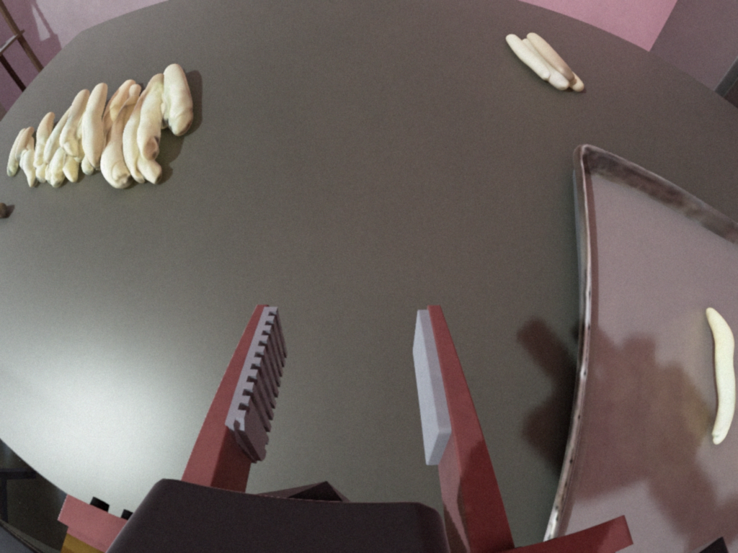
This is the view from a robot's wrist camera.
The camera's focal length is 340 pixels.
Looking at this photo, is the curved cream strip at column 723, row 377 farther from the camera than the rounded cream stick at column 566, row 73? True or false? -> False.
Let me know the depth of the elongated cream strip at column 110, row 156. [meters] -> I'd say 0.291m.
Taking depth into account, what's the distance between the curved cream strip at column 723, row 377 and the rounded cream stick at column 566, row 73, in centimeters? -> roughly 42.2cm
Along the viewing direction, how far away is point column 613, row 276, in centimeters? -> It's 26.1cm away.
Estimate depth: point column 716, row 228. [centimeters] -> 28.2cm.
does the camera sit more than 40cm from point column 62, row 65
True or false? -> True.
